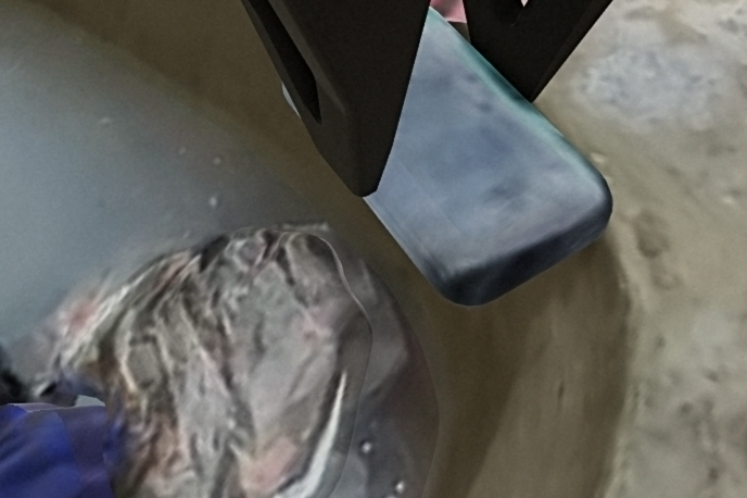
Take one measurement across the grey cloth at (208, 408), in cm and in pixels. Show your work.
Real size ~ 8.7 cm
Opposite edges: (109, 484), (355, 297)
Apparent size = sqrt((355 - 109)**2 + (484 - 297)**2) = 309 px
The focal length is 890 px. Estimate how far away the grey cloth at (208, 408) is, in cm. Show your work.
Depth = focal length * real size / apparent size = 890 * 8.7 / 309 = 25.1 cm
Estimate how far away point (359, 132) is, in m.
0.117
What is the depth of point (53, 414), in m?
0.241
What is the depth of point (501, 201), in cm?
13.9
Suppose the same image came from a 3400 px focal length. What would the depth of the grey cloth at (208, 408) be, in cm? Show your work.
Depth = focal length * real size / apparent size = 3400 * 8.7 / 309 = 95.7 cm
